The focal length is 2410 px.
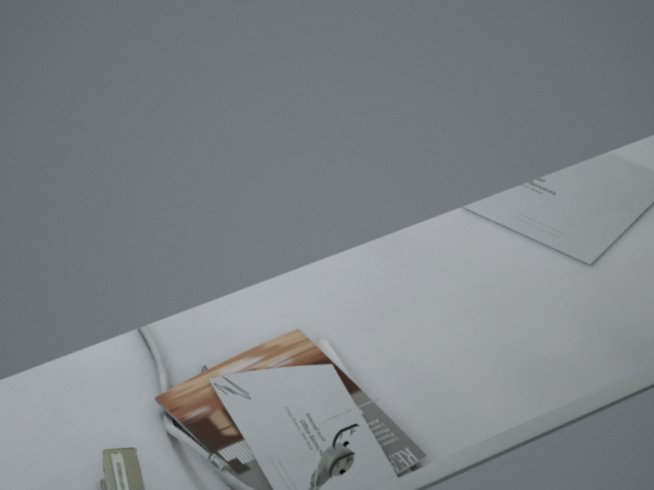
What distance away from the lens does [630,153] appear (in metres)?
3.273

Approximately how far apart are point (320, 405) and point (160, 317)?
64.0 cm

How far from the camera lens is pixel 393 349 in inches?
114.14

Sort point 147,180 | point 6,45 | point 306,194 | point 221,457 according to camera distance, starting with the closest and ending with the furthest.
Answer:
point 6,45
point 147,180
point 306,194
point 221,457

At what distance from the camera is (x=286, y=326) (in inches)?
114.83

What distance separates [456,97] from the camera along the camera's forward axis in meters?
2.232

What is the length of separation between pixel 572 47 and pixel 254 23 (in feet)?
1.324

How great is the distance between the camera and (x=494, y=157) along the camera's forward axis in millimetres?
2316

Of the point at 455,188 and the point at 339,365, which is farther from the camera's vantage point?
the point at 339,365

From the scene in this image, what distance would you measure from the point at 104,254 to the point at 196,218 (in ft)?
0.306

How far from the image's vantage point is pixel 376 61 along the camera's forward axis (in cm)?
213.7

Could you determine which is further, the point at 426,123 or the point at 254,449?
the point at 254,449

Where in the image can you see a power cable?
(171, 428)

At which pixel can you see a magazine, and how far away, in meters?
[191, 404], 2.756 meters

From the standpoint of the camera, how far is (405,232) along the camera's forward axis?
3087mm

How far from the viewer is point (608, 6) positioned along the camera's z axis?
90.29 inches

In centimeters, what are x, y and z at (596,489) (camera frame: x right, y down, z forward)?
(31.0, 28.1, 277.2)

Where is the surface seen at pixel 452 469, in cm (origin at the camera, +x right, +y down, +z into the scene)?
(13.5, 24.1, 258.9)

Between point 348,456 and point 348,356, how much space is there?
43.5 cm
